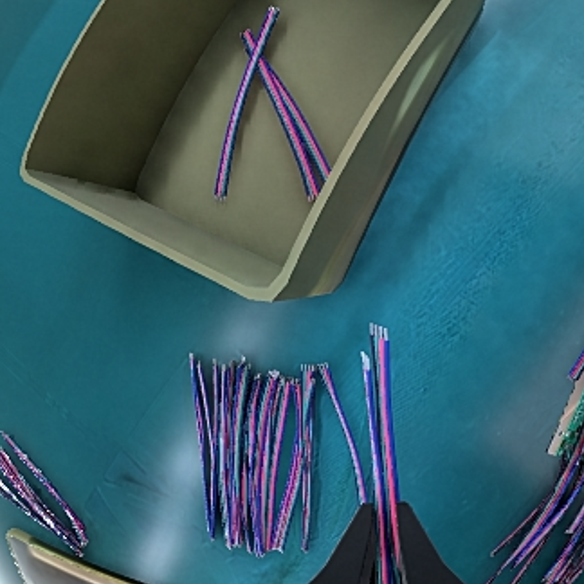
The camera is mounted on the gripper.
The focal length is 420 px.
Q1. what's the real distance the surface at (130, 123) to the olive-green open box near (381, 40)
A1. 11.7cm

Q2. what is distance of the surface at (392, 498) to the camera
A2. 9.3cm

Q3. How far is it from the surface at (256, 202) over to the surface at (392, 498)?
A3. 13.6cm

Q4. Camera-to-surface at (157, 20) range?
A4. 15.5cm

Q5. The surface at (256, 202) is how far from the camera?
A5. 18.6cm

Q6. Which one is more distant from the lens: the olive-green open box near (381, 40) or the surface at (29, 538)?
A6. the surface at (29, 538)

